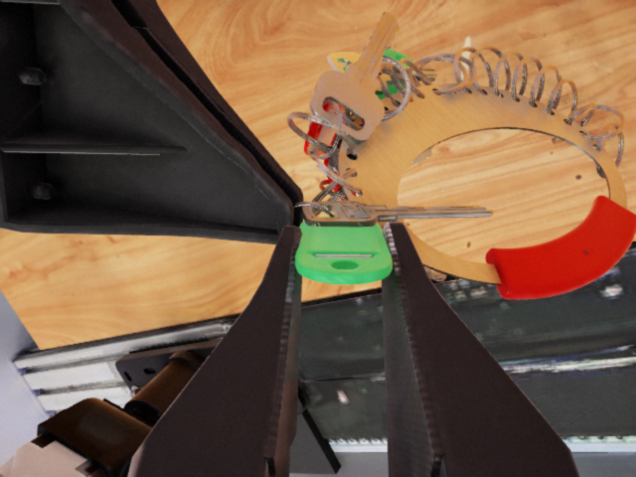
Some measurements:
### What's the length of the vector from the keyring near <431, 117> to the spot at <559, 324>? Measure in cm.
~18.9 centimetres

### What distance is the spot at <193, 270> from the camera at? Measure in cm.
~52.4 centimetres

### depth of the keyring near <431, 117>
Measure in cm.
~24.4 centimetres

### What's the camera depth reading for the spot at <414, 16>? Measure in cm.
~33.9 centimetres

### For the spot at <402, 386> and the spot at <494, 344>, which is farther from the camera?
the spot at <494, 344>

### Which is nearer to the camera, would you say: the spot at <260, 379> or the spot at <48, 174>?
the spot at <260, 379>

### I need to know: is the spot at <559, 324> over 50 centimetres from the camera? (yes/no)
no

